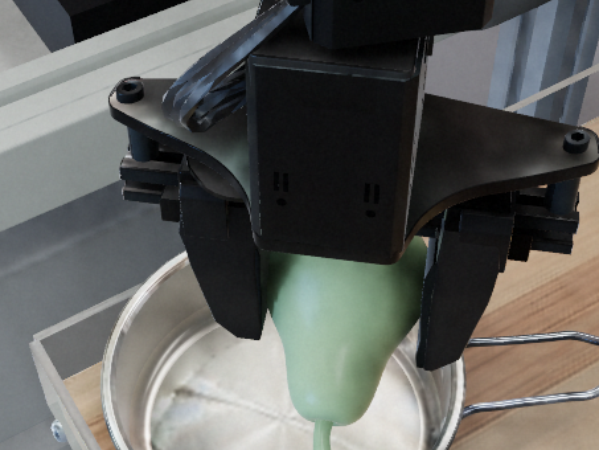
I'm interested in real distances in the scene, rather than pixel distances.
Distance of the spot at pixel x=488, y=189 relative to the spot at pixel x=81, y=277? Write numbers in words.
Forty-three centimetres.
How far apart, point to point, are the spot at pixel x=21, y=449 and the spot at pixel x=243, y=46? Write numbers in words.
Fifty-five centimetres.
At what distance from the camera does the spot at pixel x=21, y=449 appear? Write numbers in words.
Sixty-eight centimetres.
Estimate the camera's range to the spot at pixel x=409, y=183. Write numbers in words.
Twenty centimetres.
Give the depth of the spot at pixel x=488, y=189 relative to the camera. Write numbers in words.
Twenty-two centimetres.
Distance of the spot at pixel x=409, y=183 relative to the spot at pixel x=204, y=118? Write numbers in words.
Four centimetres.
